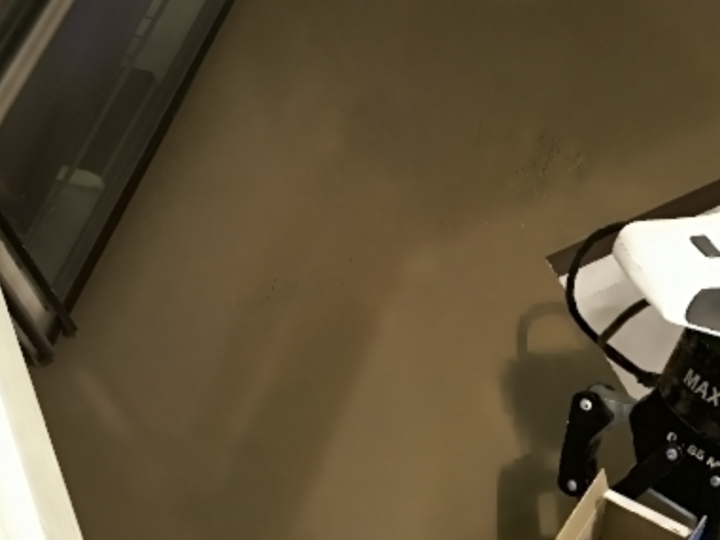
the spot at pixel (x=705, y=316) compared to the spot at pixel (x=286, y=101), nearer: the spot at pixel (x=705, y=316)
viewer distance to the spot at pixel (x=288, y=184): 1.08 m
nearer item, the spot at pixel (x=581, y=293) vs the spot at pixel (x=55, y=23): the spot at pixel (x=55, y=23)
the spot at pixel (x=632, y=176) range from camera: 1.04 m
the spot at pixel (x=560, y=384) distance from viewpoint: 0.96 m
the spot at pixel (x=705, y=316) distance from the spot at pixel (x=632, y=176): 0.44 m
